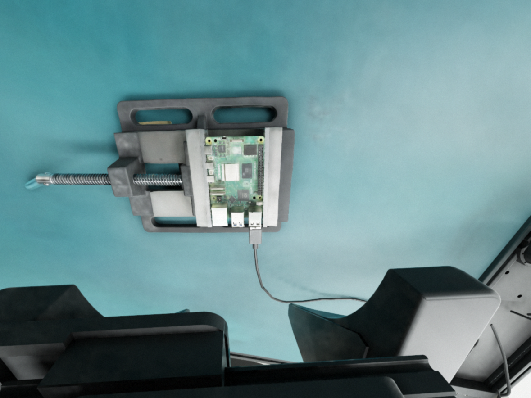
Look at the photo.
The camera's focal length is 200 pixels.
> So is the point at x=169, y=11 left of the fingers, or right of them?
left
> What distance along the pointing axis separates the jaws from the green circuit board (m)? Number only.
0.088
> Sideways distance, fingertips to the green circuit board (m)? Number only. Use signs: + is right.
0.010
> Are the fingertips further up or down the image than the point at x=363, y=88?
down
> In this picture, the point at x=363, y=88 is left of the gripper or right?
right
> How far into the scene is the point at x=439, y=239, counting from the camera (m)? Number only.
0.281
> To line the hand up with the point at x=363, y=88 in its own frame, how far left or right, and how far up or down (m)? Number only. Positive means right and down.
[0.141, -0.168]
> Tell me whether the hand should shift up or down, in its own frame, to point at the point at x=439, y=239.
down
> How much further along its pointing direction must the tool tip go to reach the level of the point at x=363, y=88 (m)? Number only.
0.137
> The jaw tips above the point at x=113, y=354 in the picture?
yes
